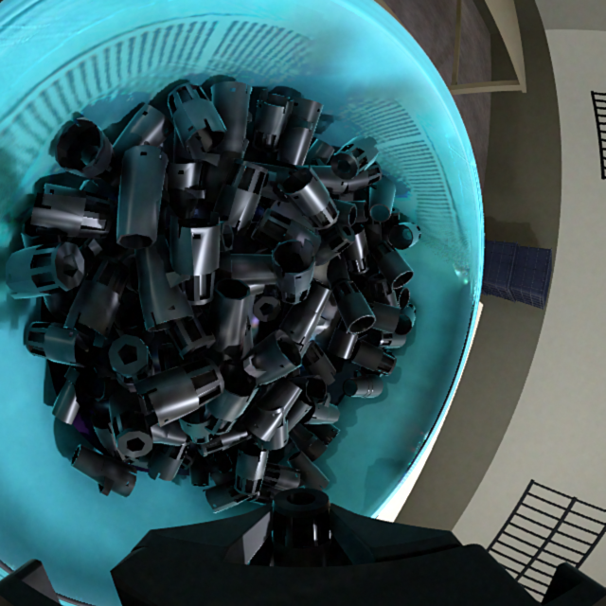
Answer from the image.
What depth does the camera see the surface at (x=392, y=77) at, in millimeters? 162 mm
How far into the scene is the surface at (x=323, y=96), counting from the camera, in millimeters? 191 mm
what depth is the surface at (x=172, y=80) at
(in millimeters) 128 mm
please estimate depth for the surface at (x=141, y=573)
(in millimeters) 32 mm
